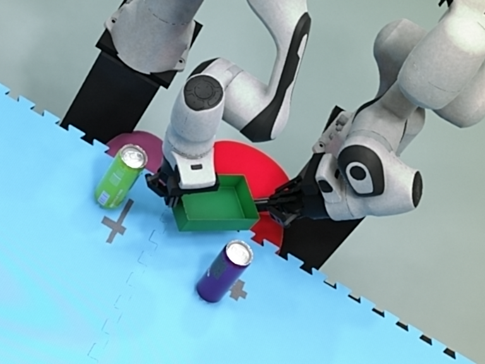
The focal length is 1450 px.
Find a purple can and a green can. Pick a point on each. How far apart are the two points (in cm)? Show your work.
Purple can: pixel (237, 249), depth ≈ 269.2 cm
Green can: pixel (117, 189), depth ≈ 275.2 cm
Gap in the image plane ≈ 25.2 cm
Depth gap = 275.2 - 269.2 = 6.0 cm
Total distance = √(gap in the image plane² + depth gap²) = √(25.2² + 6.0²) = 25.9 cm
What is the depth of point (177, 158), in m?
2.567
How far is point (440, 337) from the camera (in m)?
3.503
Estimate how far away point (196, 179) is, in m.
2.563
